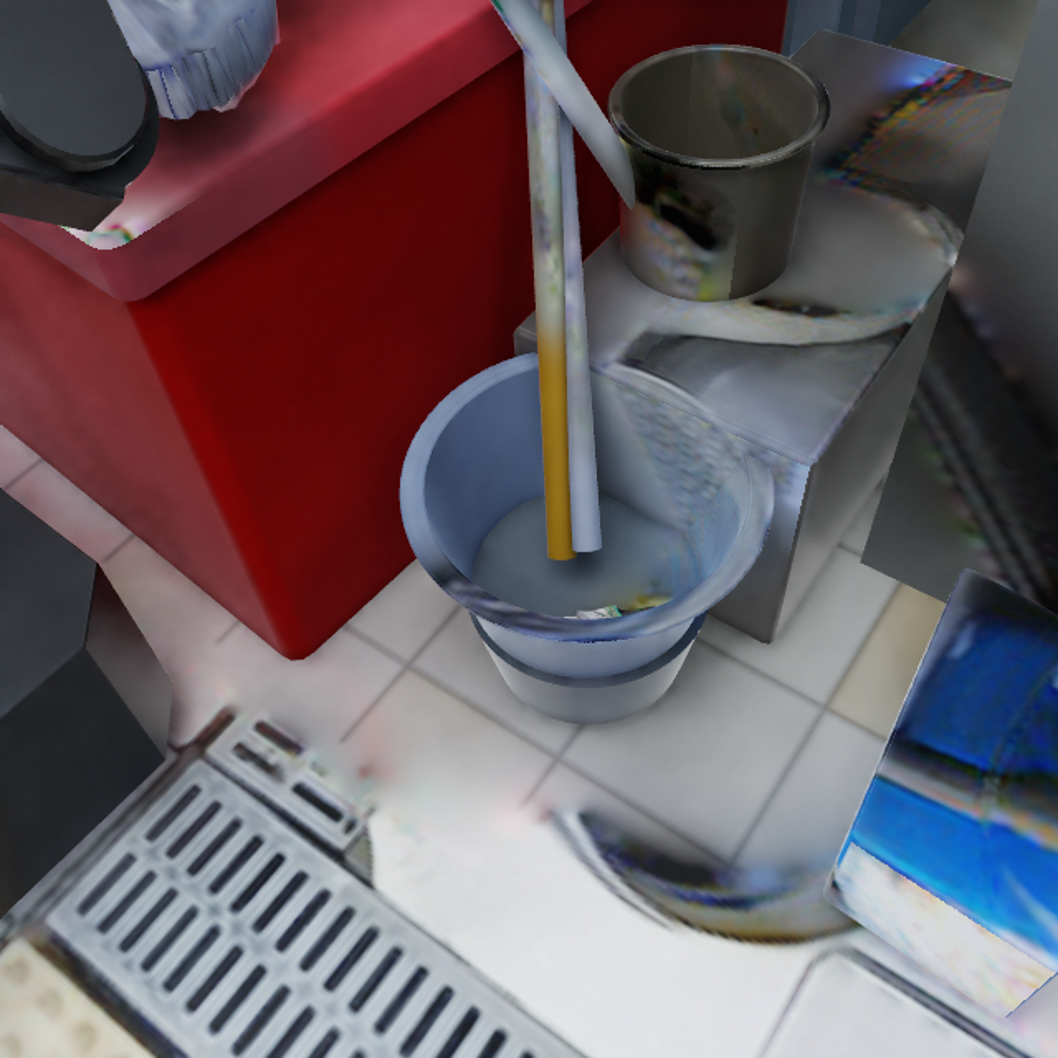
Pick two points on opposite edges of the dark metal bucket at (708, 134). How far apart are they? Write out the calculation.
Real span: about 24.0 cm
Opposite edges: (719, 45), (719, 300)
Apparent span = 300 - 45 = 255 px
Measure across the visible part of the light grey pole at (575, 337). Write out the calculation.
Real span: about 39.0 cm
Opposite edges: (564, 112), (587, 552)
Apparent span = sqrt((587 - 564)^2 + (552 - 112)^2) = 441 px
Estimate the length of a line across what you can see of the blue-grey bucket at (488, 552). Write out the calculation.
Real span: about 29.7 cm
Opposite edges: (402, 467), (707, 614)
Apparent span = sqrt((707 - 402)^2 + (614 - 467)^2) = 339 px
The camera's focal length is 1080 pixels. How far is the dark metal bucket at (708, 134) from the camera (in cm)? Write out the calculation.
Depth = focal length * real span / apparent span = 1080 * 24.0 / 255 = 101.6 cm
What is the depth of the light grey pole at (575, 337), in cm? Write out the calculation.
Depth = focal length * real span / apparent span = 1080 * 39.0 / 441 = 95.5 cm
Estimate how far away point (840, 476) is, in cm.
104.9
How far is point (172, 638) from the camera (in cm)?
119.0
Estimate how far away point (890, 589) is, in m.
1.18
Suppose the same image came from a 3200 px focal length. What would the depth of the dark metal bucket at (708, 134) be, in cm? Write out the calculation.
Depth = focal length * real span / apparent span = 3200 * 24.0 / 255 = 301.2 cm
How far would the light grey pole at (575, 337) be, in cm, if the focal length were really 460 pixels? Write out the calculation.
Depth = focal length * real span / apparent span = 460 * 39.0 / 441 = 40.7 cm
